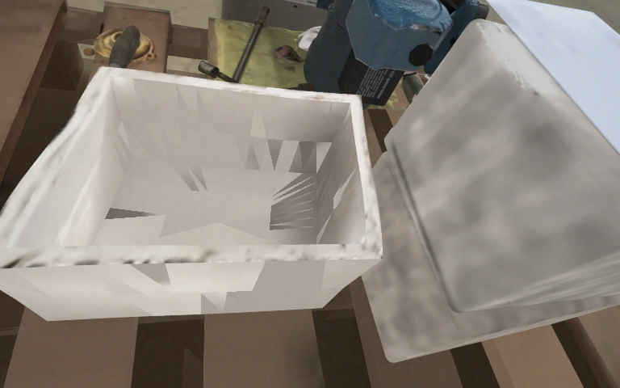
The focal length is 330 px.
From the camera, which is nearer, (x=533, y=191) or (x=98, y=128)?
(x=533, y=191)

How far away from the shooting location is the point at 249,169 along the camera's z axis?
1.297ft

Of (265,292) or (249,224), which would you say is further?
(249,224)

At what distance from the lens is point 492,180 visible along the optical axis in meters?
0.20

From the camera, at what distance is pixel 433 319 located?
0.850ft

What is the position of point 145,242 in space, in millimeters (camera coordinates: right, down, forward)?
(-156, 46, 314)

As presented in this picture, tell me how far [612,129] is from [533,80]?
4.7 cm

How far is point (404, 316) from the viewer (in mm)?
293

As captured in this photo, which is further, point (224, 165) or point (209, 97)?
point (224, 165)

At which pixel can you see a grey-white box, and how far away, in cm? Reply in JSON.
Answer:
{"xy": [462, 142], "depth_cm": 22.1}

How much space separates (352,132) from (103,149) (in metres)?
0.22

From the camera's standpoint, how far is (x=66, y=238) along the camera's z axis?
256mm

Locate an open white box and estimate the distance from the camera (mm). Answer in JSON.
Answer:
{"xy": [139, 208], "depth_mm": 332}

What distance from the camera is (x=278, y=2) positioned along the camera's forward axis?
0.76 meters

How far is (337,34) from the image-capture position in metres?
0.45

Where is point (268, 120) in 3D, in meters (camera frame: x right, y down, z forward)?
(-0.042, -0.074, 0.334)

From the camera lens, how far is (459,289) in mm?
222

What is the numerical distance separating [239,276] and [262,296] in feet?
0.18

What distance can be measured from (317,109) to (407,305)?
0.20 meters
